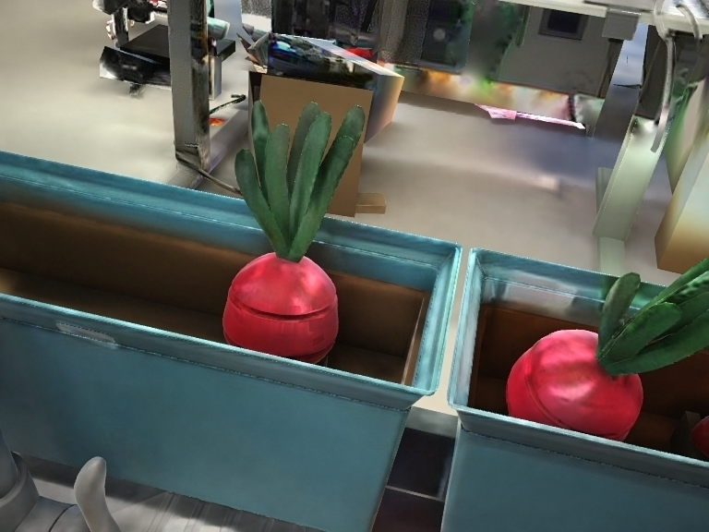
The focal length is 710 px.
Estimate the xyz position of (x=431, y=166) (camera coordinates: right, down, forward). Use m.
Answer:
(0.211, -0.272, 1.954)

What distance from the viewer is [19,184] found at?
356mm

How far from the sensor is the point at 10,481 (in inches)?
12.05

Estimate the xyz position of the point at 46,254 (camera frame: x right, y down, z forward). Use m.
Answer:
(-0.159, -0.006, 0.369)

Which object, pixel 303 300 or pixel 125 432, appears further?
pixel 125 432

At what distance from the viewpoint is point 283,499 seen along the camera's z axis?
12.88 inches

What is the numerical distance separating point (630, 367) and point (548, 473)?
0.052 metres

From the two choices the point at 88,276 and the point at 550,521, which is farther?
the point at 88,276

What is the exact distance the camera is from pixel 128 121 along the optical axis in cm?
200.0

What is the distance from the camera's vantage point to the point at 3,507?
0.301 meters

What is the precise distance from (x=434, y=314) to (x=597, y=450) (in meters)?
0.085

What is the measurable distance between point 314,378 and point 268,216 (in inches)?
2.91

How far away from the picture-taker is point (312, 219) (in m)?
0.297

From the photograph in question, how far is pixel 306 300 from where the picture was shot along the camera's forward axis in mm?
298

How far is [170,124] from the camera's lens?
79.13 inches

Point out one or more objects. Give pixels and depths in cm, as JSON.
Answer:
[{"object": "red radish", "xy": [289, 318], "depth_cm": 29.6}]

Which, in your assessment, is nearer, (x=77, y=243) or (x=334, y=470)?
(x=334, y=470)

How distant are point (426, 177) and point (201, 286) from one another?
1585 millimetres
